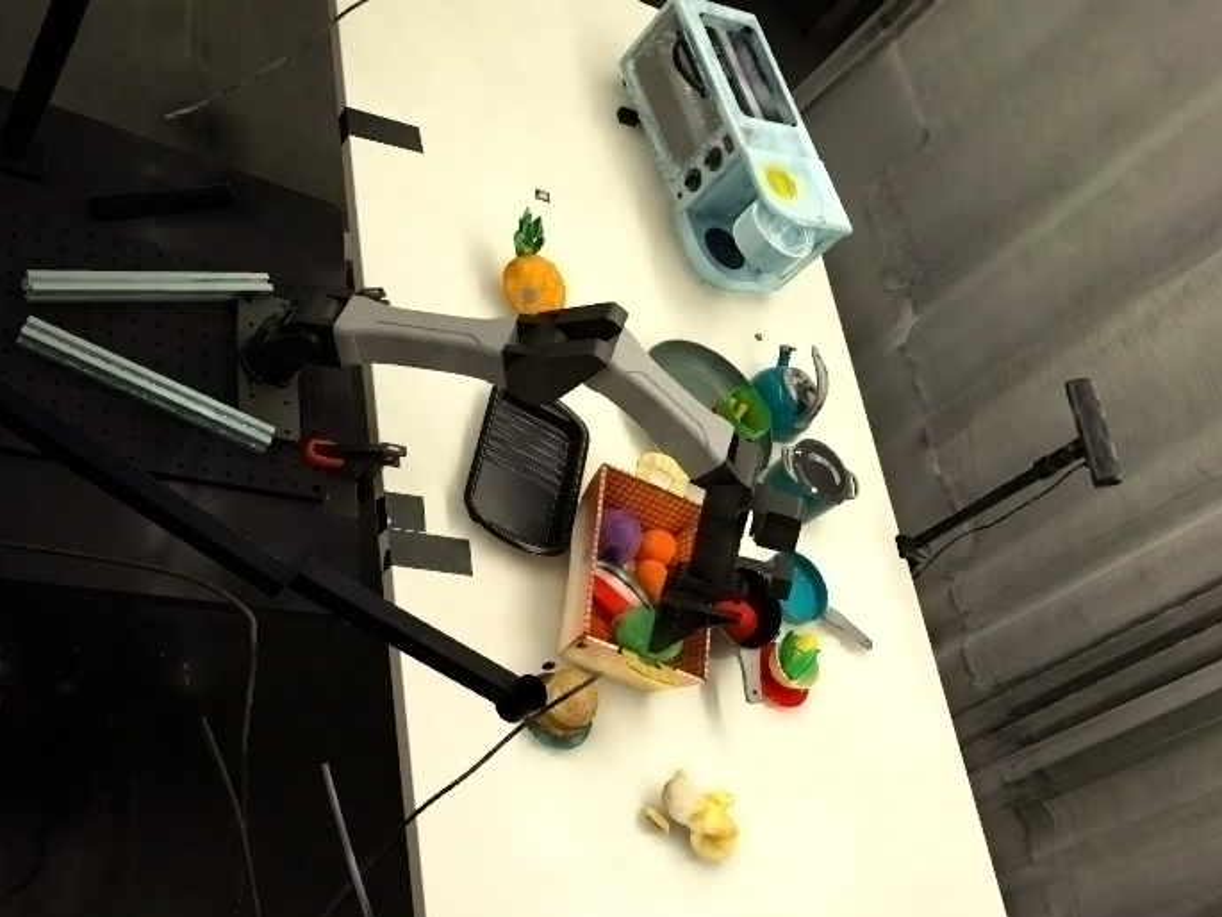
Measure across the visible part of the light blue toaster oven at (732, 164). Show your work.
Physical size ≈ 48.9 cm
Endpoints: (662, 7), (786, 283)
Size in the image = √((786 - 662)² + (283 - 7)²) = 303 px
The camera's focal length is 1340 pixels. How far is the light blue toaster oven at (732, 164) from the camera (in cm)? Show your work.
Distance = focal length · physical size / size in the image = 1340 · 48.9 / 303 = 216.3 cm
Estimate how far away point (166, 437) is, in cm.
145.8
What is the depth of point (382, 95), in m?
1.93
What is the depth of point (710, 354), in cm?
207.1
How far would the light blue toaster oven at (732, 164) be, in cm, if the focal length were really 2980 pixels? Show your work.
Distance = focal length · physical size / size in the image = 2980 · 48.9 / 303 = 480.9 cm
